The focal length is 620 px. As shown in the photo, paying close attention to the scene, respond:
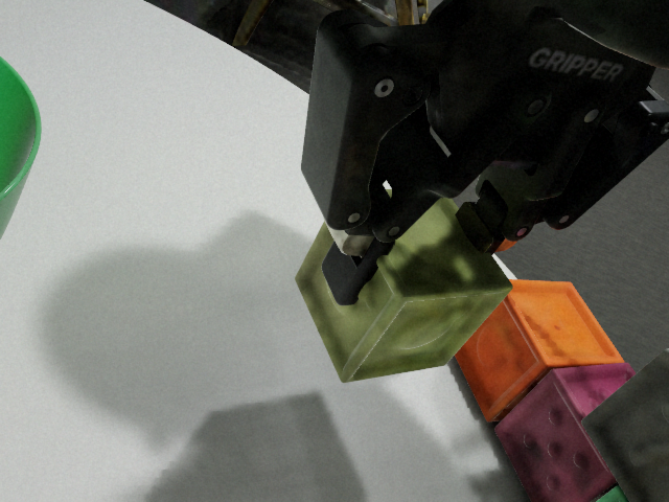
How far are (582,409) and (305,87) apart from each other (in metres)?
1.944

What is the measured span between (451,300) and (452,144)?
2.53 inches

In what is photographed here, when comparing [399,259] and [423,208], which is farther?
[399,259]

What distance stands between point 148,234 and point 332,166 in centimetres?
18.5

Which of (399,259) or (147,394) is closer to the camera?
(399,259)

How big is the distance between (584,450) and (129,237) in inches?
9.49

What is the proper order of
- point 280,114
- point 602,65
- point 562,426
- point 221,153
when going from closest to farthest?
point 602,65
point 562,426
point 221,153
point 280,114

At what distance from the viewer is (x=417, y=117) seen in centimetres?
20.3

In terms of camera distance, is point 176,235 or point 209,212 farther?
point 209,212

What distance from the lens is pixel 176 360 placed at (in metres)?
0.281

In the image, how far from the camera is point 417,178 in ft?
0.629

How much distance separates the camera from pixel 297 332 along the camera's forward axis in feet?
1.047

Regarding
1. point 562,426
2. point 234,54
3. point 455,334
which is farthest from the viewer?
point 234,54

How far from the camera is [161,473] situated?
0.243 meters

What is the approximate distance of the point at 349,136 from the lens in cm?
16.2

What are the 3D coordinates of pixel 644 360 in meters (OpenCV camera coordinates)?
(0.853, 0.301, 1.713)

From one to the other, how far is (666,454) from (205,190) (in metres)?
0.269

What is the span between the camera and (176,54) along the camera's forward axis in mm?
470

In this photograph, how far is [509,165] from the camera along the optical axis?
8.05 inches

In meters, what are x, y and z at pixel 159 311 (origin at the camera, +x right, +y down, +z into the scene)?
(-0.084, 0.029, 0.297)

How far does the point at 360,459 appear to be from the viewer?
279 millimetres

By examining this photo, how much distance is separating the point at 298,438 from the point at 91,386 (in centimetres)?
9.1

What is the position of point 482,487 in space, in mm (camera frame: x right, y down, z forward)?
(69, 111, 293)
